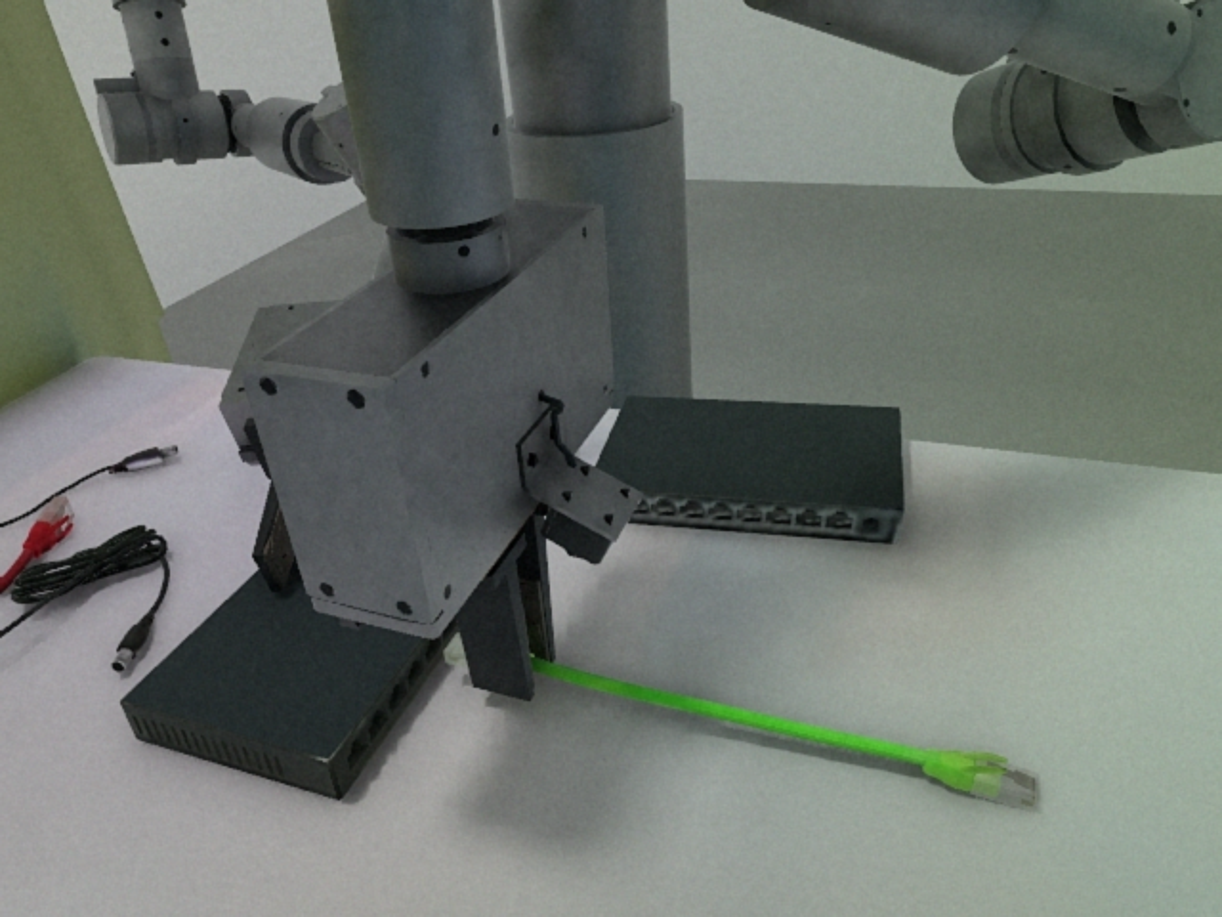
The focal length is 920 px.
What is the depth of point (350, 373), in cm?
23.1
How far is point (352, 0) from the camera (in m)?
0.229
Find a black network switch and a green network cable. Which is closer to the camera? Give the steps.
Black network switch: at (829, 459), depth ≈ 47.4 cm
Green network cable: at (583, 679), depth ≈ 36.3 cm
Compare the depths: 36.3 < 47.4
Answer: green network cable
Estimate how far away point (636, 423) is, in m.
0.521
